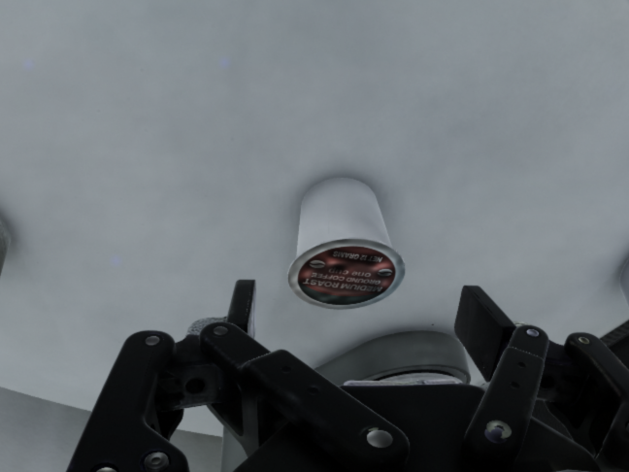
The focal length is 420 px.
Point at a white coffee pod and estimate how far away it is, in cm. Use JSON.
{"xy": [347, 214], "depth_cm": 17.1}
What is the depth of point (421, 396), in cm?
9.3
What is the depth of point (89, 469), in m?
0.067
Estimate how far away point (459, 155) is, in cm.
17.5
